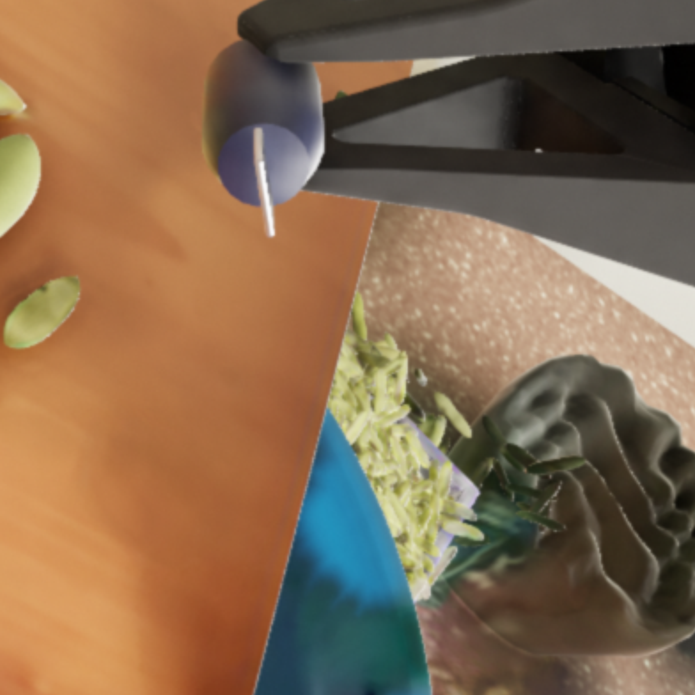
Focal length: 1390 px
1. How much larger is the depth of point (454, 383) than that of point (523, 559)? Measure in meters.
0.25
2. How much larger is the depth of point (614, 488) than that of point (348, 417)? Measure in meters.
0.35
3. How much larger is the depth of point (351, 259) than that of point (665, 256)? Measure in meters.
0.15
